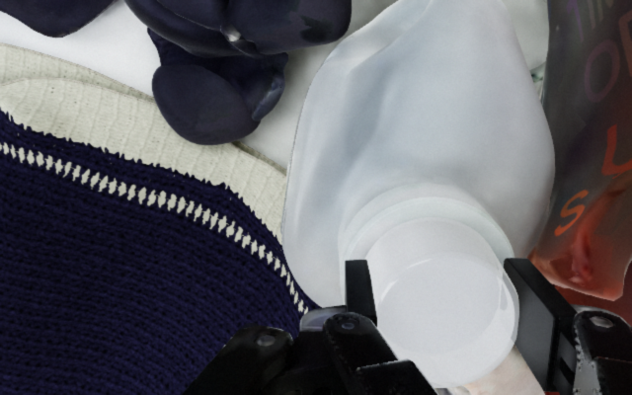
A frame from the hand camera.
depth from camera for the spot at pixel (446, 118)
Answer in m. 0.195 metres
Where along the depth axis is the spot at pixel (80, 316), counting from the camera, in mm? 466 millimetres
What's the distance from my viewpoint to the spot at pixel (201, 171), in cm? 44.6 centimetres
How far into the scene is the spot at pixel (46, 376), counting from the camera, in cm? 46.0 centimetres
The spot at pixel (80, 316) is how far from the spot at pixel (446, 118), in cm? 39.1 centimetres
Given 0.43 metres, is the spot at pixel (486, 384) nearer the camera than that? yes
